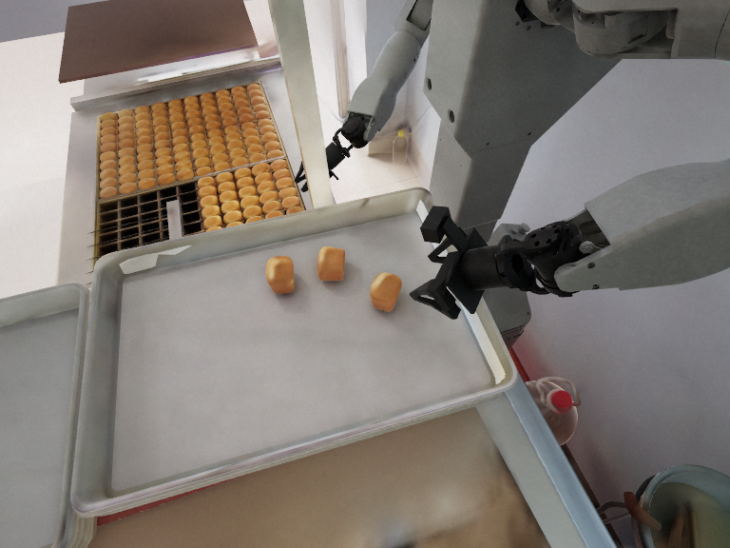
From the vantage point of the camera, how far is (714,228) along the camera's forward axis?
36.6 centimetres

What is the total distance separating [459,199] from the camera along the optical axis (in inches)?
41.07

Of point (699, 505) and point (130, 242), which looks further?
point (130, 242)

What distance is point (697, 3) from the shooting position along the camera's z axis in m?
0.456

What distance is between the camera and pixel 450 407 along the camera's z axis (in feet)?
1.871

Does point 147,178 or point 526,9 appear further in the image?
point 147,178

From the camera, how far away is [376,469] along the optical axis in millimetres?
613

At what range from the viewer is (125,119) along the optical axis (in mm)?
1594

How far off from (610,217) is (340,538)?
541 millimetres

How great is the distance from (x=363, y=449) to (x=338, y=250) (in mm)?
329

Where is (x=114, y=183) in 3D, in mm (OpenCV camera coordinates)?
(-887, -321, 1416)

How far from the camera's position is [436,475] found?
0.607m

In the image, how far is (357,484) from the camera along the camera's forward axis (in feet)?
1.975

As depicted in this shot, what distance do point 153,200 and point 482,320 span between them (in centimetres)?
127.1

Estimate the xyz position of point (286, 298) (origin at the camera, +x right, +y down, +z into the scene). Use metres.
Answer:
(-0.137, 0.042, 0.701)

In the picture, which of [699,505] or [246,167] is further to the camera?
[246,167]

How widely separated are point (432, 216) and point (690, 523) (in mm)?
913
